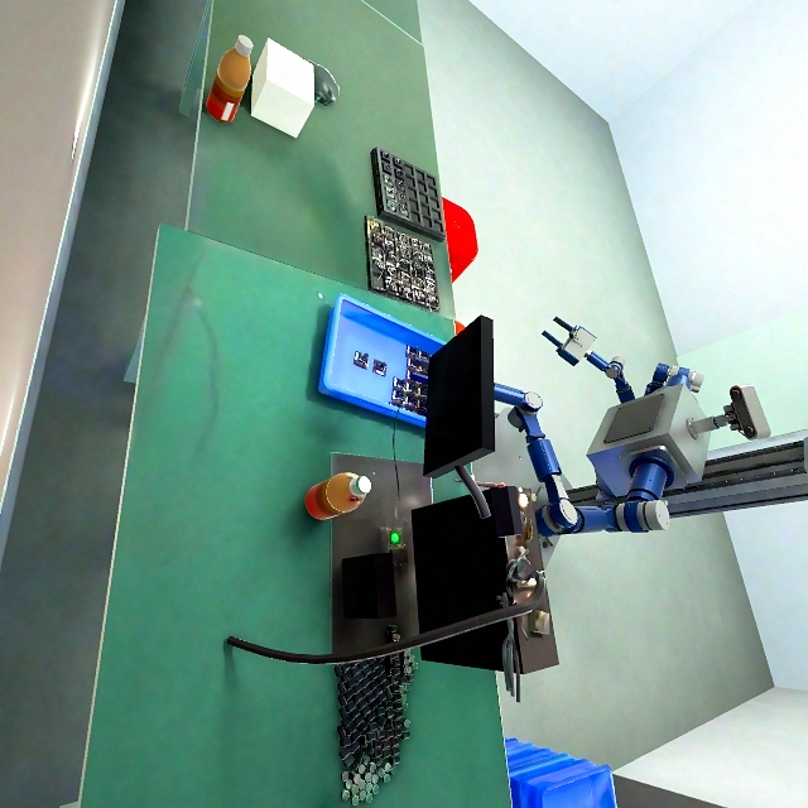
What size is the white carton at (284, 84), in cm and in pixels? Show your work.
Real span ≈ 18.3 cm
Edges: (266, 122), (298, 57)
Span in pixels = √((298 - 266)² + (122 - 57)²) = 72 px
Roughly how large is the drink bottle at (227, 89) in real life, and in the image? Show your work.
Real span ≈ 19.4 cm
Edges: (217, 121), (245, 36)
Span in pixels = √((245 - 217)² + (121 - 36)²) = 89 px
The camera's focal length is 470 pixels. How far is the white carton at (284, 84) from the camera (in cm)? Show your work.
Distance = focal length · real span / span in pixels = 470 · 18.3 / 72 = 119.5 cm
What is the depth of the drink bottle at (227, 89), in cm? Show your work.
Distance = focal length · real span / span in pixels = 470 · 19.4 / 89 = 102.4 cm
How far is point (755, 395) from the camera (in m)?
1.271
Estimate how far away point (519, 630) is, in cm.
69.4
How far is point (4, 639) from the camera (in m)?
1.170
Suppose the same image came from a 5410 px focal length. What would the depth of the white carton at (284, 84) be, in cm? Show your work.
Distance = focal length · real span / span in pixels = 5410 · 18.3 / 72 = 1375.0 cm
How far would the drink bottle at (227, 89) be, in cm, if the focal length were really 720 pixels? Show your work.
Distance = focal length · real span / span in pixels = 720 · 19.4 / 89 = 156.9 cm
